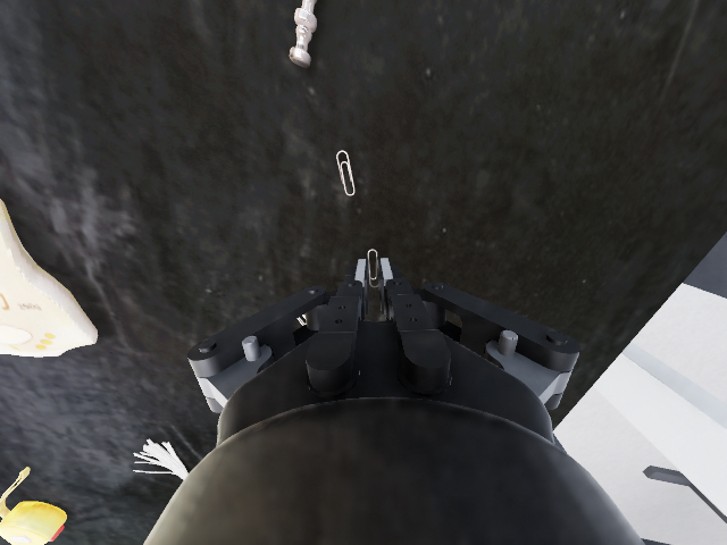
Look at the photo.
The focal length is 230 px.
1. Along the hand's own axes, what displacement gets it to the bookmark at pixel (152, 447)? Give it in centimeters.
27.0 cm to the left, 25.1 cm down and 3.1 cm forward.
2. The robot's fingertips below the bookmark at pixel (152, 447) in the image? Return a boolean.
False.
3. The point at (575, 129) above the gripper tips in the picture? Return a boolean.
True.
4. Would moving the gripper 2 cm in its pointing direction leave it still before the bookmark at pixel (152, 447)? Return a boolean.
True
